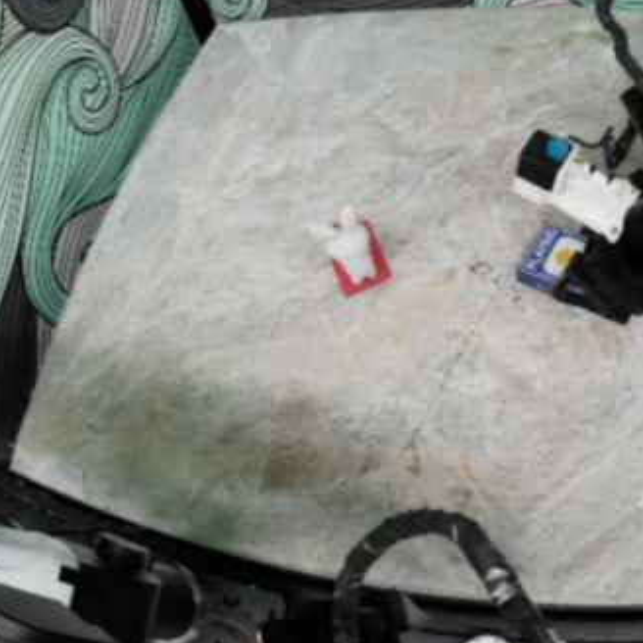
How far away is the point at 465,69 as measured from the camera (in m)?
0.64

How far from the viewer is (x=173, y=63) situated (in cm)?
84.7

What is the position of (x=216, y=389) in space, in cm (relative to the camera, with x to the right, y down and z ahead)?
(-9.9, 6.5, 54.6)

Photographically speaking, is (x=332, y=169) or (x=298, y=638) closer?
(x=298, y=638)

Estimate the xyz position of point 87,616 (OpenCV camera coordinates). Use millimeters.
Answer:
(-149, 178, 309)

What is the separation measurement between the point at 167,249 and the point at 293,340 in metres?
0.20

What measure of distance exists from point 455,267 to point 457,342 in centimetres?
7.5

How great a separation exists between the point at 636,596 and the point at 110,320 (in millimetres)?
558

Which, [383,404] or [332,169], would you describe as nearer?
[383,404]

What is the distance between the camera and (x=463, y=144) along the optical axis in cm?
58.4

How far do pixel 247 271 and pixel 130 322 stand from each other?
5.69 inches

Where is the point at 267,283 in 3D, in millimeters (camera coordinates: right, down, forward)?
(-54, -36, 580)

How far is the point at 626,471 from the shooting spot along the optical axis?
397mm

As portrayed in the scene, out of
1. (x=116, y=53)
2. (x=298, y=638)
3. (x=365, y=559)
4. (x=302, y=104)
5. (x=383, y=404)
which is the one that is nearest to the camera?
(x=365, y=559)

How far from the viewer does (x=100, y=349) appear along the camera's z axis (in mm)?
610

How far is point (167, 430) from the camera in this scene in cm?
54.3

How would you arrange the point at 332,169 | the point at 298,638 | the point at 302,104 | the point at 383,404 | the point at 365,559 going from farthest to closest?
the point at 302,104 → the point at 332,169 → the point at 383,404 → the point at 298,638 → the point at 365,559

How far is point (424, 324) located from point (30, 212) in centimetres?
48.8

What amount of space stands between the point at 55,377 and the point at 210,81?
1.460 feet

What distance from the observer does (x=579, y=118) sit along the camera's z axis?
1.812 ft

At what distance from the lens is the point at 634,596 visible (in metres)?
0.36

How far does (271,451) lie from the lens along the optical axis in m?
0.50

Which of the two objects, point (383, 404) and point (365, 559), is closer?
point (365, 559)
